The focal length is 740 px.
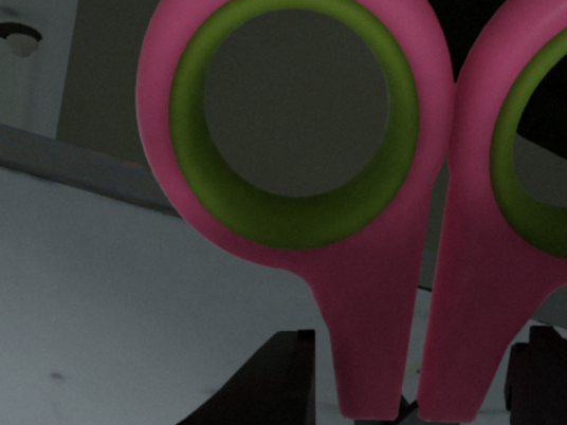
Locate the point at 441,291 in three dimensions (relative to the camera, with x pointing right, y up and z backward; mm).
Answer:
(18, -9, -84)

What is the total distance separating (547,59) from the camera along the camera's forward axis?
0.07 meters

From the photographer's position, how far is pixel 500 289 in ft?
0.27

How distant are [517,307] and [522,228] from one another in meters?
0.01

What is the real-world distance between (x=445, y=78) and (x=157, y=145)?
29 millimetres

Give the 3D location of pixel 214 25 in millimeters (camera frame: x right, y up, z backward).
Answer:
(-6, 17, -66)

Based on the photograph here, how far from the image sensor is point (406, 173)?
0.07m

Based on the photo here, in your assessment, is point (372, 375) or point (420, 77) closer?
point (420, 77)

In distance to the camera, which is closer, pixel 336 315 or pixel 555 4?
pixel 555 4

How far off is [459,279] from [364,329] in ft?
0.04

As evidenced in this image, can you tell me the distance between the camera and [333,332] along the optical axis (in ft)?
0.29

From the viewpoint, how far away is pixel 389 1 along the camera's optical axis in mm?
64

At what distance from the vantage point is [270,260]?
0.265 ft

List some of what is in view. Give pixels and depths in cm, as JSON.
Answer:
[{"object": "scissors", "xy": [353, 259], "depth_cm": 8.0}]

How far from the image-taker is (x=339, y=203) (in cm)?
7.9

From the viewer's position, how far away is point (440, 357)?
88 mm

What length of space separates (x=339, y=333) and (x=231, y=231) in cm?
1.9
